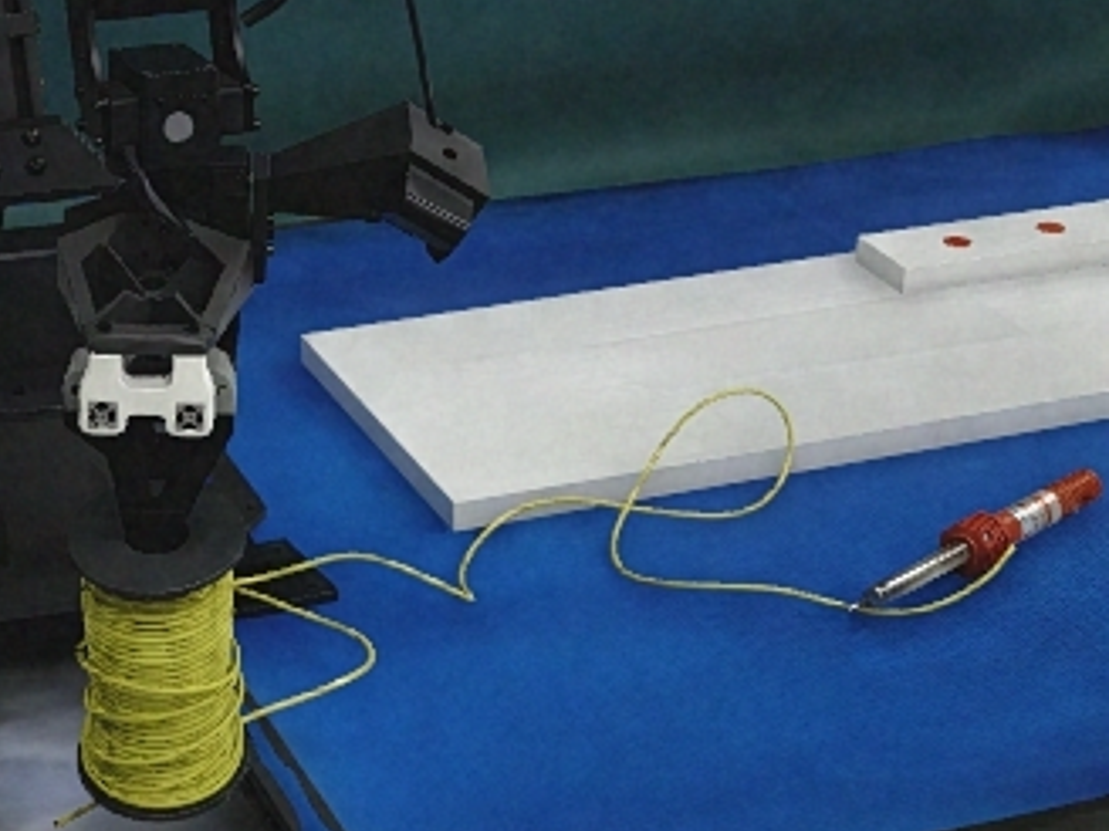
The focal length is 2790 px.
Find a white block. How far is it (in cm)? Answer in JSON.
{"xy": [1036, 241], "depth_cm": 158.3}
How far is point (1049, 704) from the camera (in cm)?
118.8
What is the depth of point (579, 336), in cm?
151.7
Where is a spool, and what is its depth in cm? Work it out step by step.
Location: (150, 653)
Edges: (157, 554), (161, 820)
Size in pixels = sqrt((161 - 157)^2 + (820 - 554)^2) = 266 px
Actual size ≈ 10.2 cm
Distance = focal length * actual size / size in pixels = 2790 * 10.2 / 266 = 107.0 cm
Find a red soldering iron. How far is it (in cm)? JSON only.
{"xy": [978, 555], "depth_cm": 127.9}
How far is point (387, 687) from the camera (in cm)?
121.2
